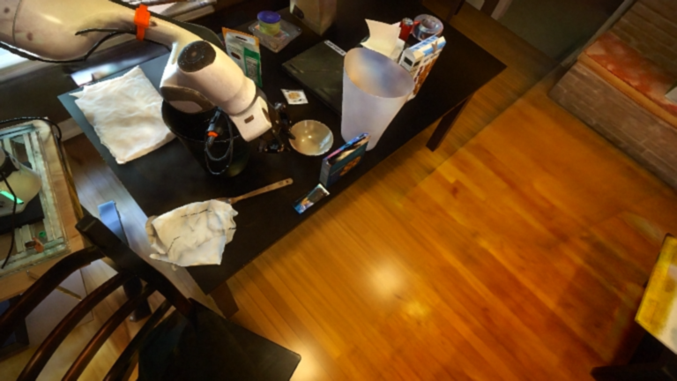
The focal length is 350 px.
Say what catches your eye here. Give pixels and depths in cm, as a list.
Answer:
- translucent white bin (368, 98): 110.3 cm
- wooden spoon (270, 188): 121.4 cm
- black chair (222, 354): 121.4 cm
- white cloth (135, 108): 127.4 cm

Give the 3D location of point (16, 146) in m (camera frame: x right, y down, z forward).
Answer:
(-1.081, -0.146, 1.165)

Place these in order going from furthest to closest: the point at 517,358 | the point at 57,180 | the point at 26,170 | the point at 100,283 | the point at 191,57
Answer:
the point at 517,358, the point at 100,283, the point at 57,180, the point at 26,170, the point at 191,57

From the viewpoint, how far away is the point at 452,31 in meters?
1.86

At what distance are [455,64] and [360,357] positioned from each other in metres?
1.52

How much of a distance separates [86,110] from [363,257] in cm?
142.2

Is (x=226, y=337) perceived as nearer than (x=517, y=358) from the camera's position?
Yes

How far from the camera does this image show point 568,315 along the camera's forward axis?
196.9cm

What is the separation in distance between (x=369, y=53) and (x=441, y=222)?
4.184ft

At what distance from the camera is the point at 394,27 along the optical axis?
1572mm

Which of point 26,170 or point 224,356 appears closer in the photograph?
point 26,170

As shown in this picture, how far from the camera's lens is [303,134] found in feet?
4.40

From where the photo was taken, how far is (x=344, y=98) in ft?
3.98

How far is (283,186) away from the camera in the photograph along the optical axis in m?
1.23

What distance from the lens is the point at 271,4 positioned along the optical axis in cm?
240.4

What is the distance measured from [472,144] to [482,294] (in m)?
1.09

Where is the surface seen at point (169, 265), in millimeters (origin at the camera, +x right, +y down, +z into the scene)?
(-861, 380, 1771)

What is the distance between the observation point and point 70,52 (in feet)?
1.99
